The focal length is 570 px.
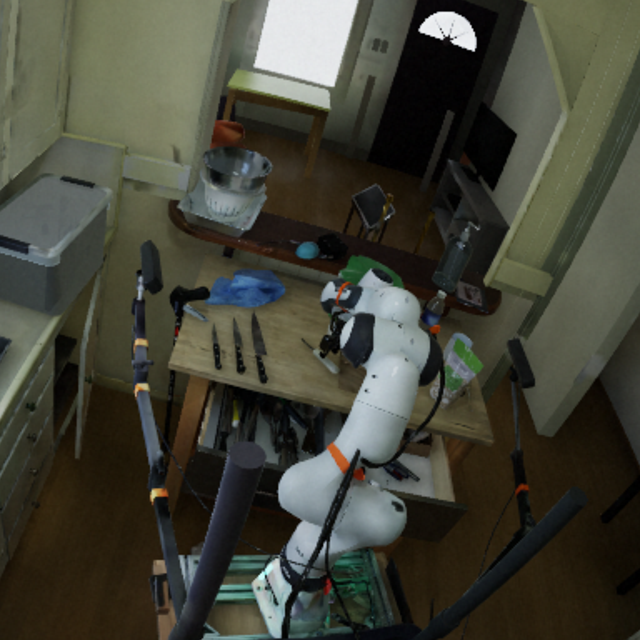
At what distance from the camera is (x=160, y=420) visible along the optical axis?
8.398 feet

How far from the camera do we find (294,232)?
2118mm

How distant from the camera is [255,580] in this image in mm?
1214

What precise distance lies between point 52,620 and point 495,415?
2.68 metres

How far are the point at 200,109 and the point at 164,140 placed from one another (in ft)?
0.60

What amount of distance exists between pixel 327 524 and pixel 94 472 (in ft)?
5.06

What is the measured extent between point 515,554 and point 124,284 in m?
1.91

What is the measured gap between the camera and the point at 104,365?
254.1 cm

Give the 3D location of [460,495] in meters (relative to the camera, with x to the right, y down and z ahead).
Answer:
(0.740, 0.877, 2.791)

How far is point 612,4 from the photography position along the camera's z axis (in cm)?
161.7

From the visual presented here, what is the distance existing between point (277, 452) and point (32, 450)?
2.612ft

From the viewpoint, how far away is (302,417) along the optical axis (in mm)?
1851

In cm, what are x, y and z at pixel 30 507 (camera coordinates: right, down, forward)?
(-100.0, 68.0, 177.6)

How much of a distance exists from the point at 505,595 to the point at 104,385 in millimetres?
2153

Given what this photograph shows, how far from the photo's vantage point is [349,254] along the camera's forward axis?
211.3cm

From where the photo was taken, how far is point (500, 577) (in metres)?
0.84

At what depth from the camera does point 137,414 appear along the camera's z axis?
2542mm

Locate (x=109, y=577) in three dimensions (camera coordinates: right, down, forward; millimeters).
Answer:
(-739, 961, 1868)
